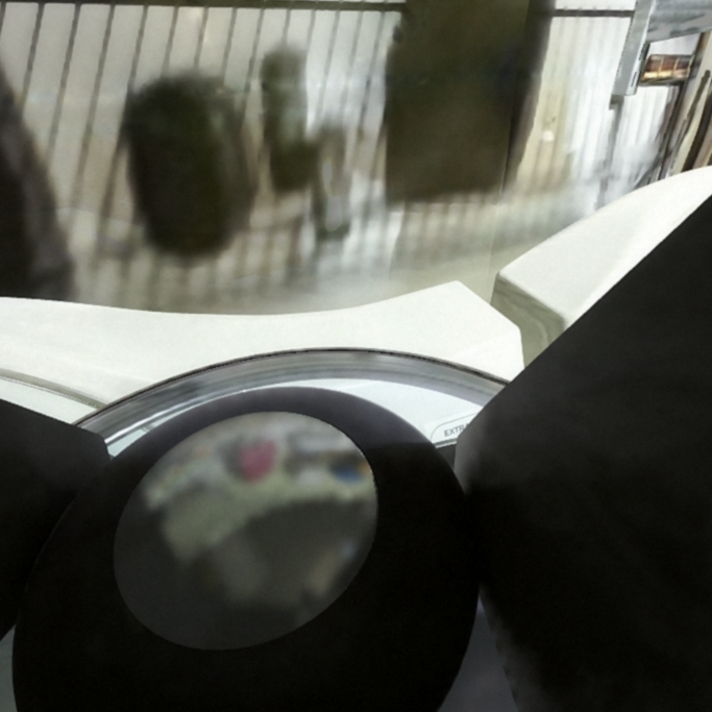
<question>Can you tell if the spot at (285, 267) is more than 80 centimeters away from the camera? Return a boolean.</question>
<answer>false</answer>
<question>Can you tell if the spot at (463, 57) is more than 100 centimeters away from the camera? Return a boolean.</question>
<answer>false</answer>
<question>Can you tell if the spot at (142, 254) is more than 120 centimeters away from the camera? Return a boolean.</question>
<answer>false</answer>
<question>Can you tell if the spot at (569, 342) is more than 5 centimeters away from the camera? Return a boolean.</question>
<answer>false</answer>
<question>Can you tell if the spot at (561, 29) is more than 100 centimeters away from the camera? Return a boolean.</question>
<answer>false</answer>
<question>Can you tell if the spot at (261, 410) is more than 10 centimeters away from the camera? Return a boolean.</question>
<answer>false</answer>
